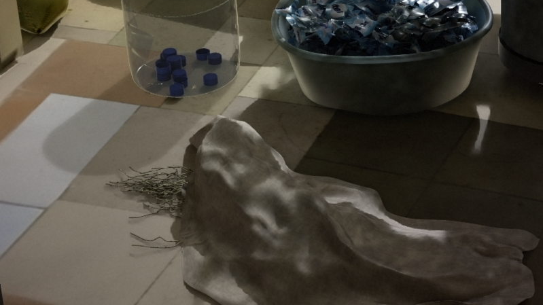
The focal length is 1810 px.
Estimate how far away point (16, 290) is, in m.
3.053
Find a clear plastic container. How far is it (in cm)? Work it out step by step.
Position in the image: (178, 51)
Endpoints: (125, 36), (238, 28)
Span in pixels = √((238 - 125)² + (36 - 28)²) = 113 px
Actual span ≈ 22.7 cm
Depth = focal length · actual span / span in pixels = 1810 · 22.7 / 113 = 363.6 cm
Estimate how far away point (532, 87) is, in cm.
360.3
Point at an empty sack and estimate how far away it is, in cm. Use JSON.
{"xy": [356, 246], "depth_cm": 300.5}
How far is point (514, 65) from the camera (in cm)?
353.7
